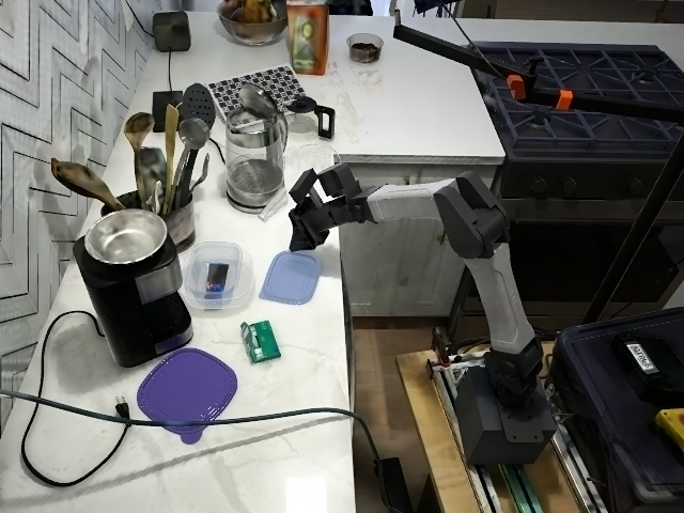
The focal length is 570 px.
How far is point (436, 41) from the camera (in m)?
1.095
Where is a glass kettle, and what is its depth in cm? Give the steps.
Pixel: (254, 129)
Endpoints: (254, 206), (258, 85)
Apparent size = √((258 - 254)² + (206 - 85)²) = 121 px
Actual size ≈ 30.0 cm
Distance from the camera = focal length × actual size / apparent size = 570 × 30.0 / 121 = 141.3 cm
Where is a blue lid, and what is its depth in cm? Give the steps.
Pixel: (291, 281)
Endpoints: (267, 272), (317, 282)
Apparent size = √((317 - 267)² + (282 - 272)²) = 51 px
Actual size ≈ 11.8 cm
Distance from the camera = focal length × actual size / apparent size = 570 × 11.8 / 51 = 131.9 cm
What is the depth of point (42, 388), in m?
1.097
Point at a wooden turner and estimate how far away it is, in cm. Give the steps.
Pixel: (171, 140)
Endpoints: (168, 203), (172, 105)
Apparent size = √((172 - 168)² + (203 - 105)²) = 98 px
Actual size ≈ 22.3 cm
Distance from the camera = focal length × actual size / apparent size = 570 × 22.3 / 98 = 129.7 cm
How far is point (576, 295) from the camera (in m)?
2.079
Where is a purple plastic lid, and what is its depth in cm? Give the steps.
Pixel: (201, 390)
Endpoints: (140, 384), (237, 384)
Apparent size = 237 - 140 = 97 px
Actual size ≈ 18.6 cm
Distance from the camera = focal length × actual size / apparent size = 570 × 18.6 / 97 = 109.3 cm
